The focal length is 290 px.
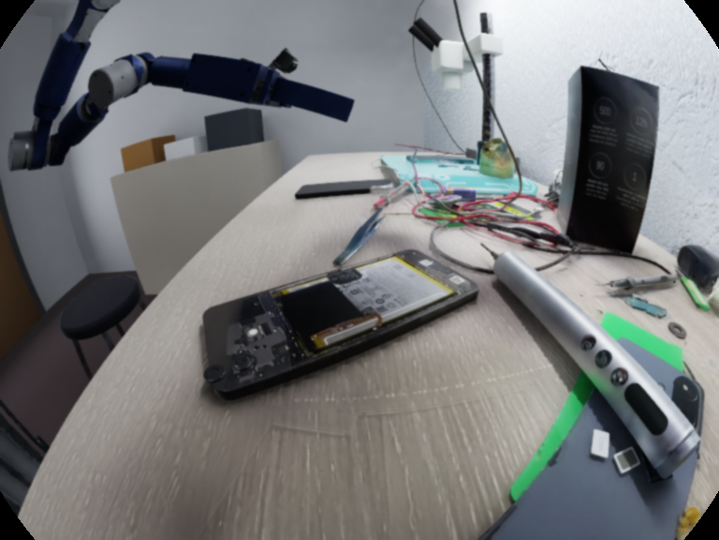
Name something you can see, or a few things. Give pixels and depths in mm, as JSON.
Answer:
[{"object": "black computer mouse", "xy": [688, 256], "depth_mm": 170}, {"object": "open black phone", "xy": [330, 334], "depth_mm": 141}, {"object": "tall black box", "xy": [621, 136], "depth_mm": 182}, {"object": "silver electric screwdriver", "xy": [651, 410], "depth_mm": 60}, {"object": "microscope", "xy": [446, 52], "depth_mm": 531}]

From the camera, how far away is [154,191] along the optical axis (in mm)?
1267

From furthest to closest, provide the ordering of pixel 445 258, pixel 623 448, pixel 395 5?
pixel 395 5 → pixel 445 258 → pixel 623 448

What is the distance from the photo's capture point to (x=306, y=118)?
149.3 cm

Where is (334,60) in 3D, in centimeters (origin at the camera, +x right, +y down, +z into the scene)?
(-13.9, -117.3, 133.4)

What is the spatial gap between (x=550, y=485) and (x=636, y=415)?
1.73 inches

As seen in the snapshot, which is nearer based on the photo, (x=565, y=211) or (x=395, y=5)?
(x=565, y=211)

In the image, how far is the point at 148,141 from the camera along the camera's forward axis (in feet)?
3.94

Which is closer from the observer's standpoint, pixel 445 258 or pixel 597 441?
pixel 597 441

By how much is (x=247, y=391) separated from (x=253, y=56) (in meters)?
1.83

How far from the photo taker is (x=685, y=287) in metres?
0.15

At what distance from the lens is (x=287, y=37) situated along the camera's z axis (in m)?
1.25

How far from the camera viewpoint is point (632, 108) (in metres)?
0.16

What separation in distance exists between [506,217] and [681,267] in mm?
241

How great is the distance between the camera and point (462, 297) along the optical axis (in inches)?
6.48

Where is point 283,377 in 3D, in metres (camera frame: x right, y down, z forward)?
(-0.034, 0.047, 0.120)

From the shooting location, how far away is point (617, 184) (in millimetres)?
204

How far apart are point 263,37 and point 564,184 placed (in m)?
1.75
